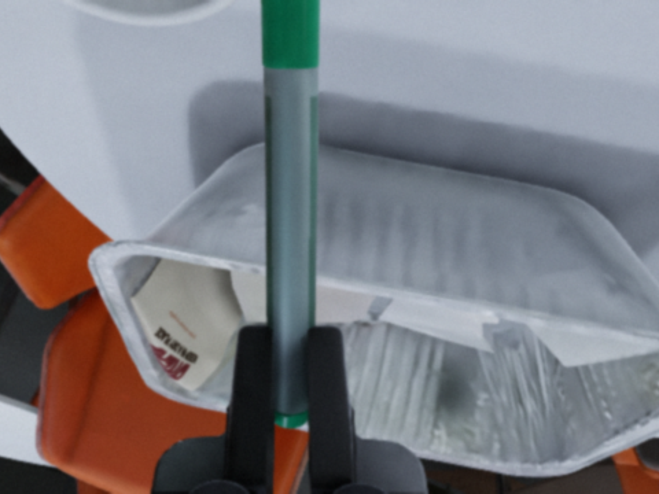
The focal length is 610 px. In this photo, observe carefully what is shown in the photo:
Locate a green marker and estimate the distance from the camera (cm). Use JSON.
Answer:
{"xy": [282, 206], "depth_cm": 11.3}

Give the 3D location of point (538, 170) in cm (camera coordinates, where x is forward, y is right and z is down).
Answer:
(33.8, 11.3, -4.1)

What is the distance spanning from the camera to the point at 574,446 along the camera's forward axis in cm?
43.0

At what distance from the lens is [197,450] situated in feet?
0.34

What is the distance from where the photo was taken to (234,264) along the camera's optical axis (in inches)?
10.61

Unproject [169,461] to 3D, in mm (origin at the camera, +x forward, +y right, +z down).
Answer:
(101, -27, 36)

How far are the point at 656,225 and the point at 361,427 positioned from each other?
0.25m

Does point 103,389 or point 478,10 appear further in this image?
point 103,389

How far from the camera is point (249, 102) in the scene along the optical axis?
328 millimetres

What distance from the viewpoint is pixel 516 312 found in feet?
0.87

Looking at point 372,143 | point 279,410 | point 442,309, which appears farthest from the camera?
point 442,309

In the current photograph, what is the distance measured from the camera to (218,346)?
1.522ft

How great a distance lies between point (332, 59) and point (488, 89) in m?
0.07

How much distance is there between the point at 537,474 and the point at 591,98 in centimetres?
30.8

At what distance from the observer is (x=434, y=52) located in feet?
0.93

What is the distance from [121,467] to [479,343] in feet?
3.22

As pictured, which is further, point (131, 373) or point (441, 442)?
point (131, 373)

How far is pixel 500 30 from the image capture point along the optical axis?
26.8cm
